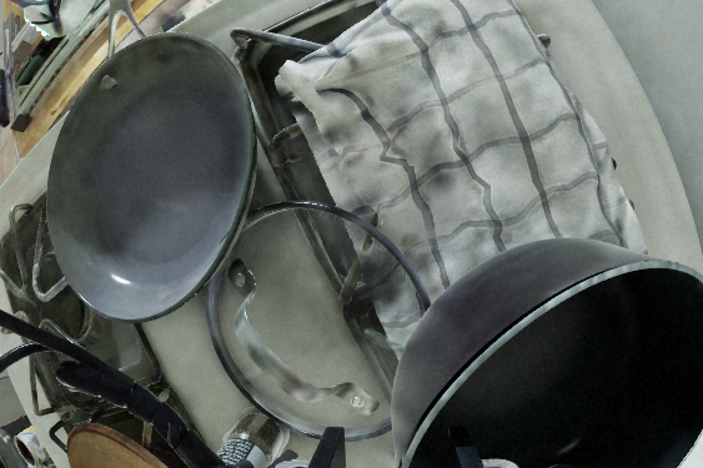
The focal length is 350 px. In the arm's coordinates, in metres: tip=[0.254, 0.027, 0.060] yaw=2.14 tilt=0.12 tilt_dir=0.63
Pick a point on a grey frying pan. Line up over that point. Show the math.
Grey frying pan: pixel (152, 110)
Where the gripper would land: (394, 397)
Gap right in the picture ≈ -0.196 m
Gap up in the picture ≈ 0.185 m
Picture right, in the arm's axes = (cos(yaw), sin(yaw)) = (cos(2.14), sin(2.14)) = (-0.539, 0.842)
Picture up, in the arm's axes = (-sin(yaw), cos(yaw)) = (-0.842, -0.539)
Move = gap right · picture right + gap up · picture up = -0.196 · (-0.539, 0.842) + 0.185 · (-0.842, -0.539) = (-0.050, -0.265) m
Goal = tip + move = (0.254, 0.027) + (-0.050, -0.265) = (0.204, -0.238) m
Distance to move = √((-0.050)² + (-0.265)²) = 0.270 m
Lined up before the move (within 0.02 m)? 0.270 ≥ 0.02, so no
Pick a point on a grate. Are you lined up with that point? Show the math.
Grate: pixel (19, 291)
Where the gripper would land: (394, 397)
Gap right in the picture ≈ -0.360 m
Gap up in the picture ≈ 0.026 m
Picture right, in the arm's axes = (cos(yaw), sin(yaw)) = (cos(2.14), sin(2.14)) = (-0.539, 0.842)
Picture up, in the arm's axes = (-sin(yaw), cos(yaw)) = (-0.842, -0.539)
Move = gap right · picture right + gap up · picture up = -0.360 · (-0.539, 0.842) + 0.026 · (-0.842, -0.539) = (0.172, -0.317) m
Goal = tip + move = (0.254, 0.027) + (0.172, -0.317) = (0.426, -0.290) m
Distance to move = √(0.172² + (-0.317)²) = 0.361 m
Lined up (within 0.02 m)? 0.361 ≥ 0.02, so no
